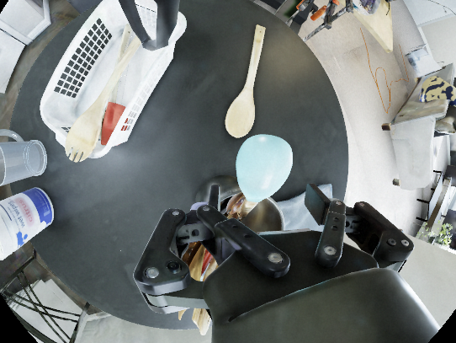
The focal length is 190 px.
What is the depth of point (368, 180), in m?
1.567
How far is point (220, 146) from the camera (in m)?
0.408
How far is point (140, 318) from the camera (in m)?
0.384
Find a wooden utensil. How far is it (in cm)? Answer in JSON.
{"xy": [83, 128], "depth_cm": 24.2}
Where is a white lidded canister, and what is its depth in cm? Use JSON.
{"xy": [31, 218], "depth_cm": 21.8}
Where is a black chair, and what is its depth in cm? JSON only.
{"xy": [86, 305], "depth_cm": 54.0}
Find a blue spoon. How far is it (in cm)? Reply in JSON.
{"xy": [260, 160], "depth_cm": 17.1}
